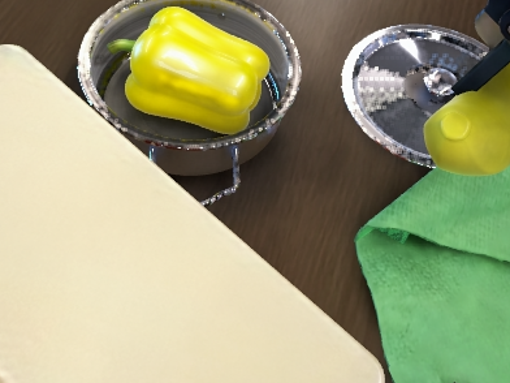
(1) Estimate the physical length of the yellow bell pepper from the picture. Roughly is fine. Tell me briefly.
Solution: Somewhere around 7 cm.
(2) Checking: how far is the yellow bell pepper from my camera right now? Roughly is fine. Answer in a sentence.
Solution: It's roughly 33 cm from the lens.
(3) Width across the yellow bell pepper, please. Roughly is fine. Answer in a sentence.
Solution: That'd be about 5 cm.
